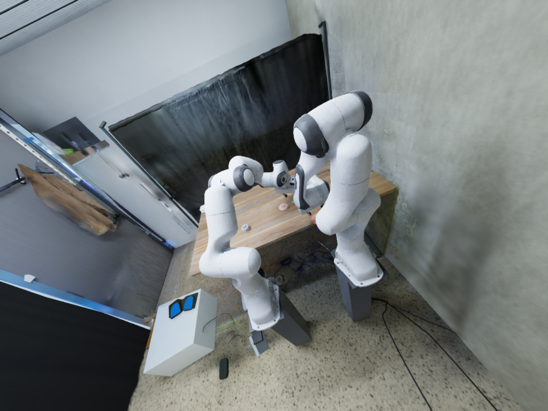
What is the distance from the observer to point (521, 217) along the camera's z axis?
57.3 cm

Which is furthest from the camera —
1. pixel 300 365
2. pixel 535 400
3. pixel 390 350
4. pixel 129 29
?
pixel 129 29

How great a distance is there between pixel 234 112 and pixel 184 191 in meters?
0.779

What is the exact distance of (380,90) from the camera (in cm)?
91.0

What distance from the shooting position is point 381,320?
4.224 feet

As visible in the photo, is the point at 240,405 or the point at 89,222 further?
the point at 89,222

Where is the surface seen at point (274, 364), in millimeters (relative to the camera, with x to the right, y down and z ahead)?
(2, 1253, 1319)

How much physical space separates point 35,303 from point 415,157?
2642mm

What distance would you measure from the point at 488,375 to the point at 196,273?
183.9 cm

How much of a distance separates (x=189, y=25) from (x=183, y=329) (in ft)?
8.565

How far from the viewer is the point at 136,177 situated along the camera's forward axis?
6.651 feet

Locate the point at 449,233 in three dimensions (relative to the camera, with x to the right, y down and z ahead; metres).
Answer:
(0.902, 0.142, 0.860)

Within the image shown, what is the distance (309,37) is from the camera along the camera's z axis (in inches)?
43.72

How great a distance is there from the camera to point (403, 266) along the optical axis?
139.2cm

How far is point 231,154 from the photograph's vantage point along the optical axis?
142.1 centimetres

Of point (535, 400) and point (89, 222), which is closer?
point (535, 400)

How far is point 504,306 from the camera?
2.438ft
